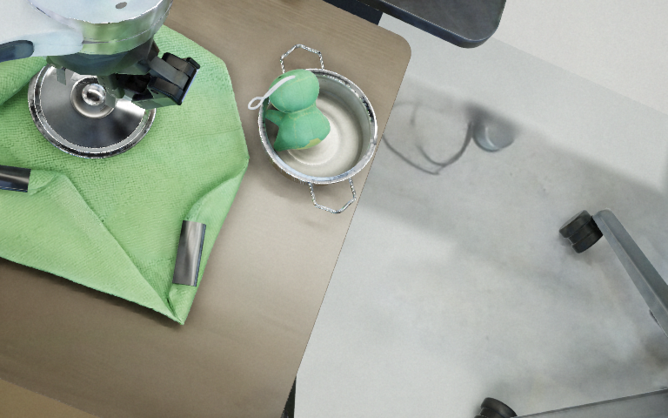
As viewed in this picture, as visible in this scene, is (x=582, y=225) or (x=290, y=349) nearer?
(x=290, y=349)

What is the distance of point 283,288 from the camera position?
2.288 feet

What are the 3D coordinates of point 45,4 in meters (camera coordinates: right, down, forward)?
(-0.138, -0.098, 0.421)

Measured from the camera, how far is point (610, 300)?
5.121 feet

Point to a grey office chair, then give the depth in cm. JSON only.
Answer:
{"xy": [648, 282], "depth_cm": 144.4}

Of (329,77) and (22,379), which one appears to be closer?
(22,379)

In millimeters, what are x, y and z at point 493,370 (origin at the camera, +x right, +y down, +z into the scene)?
(267, 270, 1473)

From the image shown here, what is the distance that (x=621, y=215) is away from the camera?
1.61m

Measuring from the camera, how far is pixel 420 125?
1565mm

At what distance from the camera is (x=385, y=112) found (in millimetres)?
760

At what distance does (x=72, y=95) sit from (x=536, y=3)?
121.2cm

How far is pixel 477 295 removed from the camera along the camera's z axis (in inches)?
59.17

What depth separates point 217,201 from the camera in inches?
27.19

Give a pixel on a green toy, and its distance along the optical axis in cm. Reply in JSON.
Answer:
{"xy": [297, 87], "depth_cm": 68.8}

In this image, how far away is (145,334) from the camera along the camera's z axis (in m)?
0.66

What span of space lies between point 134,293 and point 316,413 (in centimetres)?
78.1

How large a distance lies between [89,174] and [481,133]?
3.354ft

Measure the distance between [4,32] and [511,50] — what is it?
4.377 feet

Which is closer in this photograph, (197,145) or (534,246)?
(197,145)
